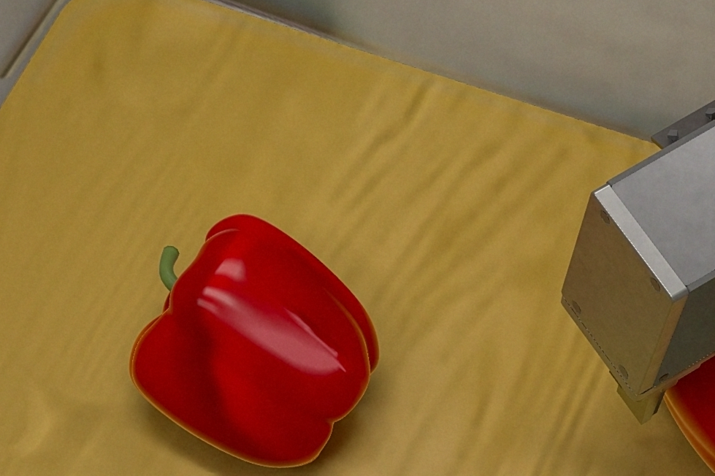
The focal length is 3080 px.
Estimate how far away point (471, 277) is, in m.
1.182
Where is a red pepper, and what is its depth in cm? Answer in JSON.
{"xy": [274, 312], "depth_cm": 107.9}
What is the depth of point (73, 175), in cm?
121.5
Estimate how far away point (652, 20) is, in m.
1.158
